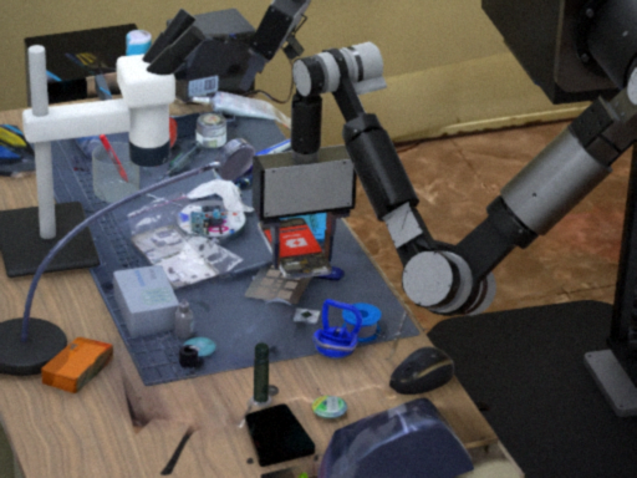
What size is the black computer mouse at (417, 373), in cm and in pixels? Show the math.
Physical span ≈ 9.4 cm
Endpoints: (390, 387), (450, 357)
Apparent span = sqrt((450 - 390)^2 + (387 - 357)^2) = 67 px
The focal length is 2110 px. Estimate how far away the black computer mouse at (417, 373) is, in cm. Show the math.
Distance from the camera = focal length * physical span / apparent span = 2110 * 9.4 / 67 = 296.0 cm
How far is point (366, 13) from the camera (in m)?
4.73
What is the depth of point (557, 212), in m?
2.78
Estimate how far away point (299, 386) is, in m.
2.91
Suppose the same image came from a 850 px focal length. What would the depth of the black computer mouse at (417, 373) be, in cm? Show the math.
Distance from the camera = focal length * physical span / apparent span = 850 * 9.4 / 67 = 119.3 cm
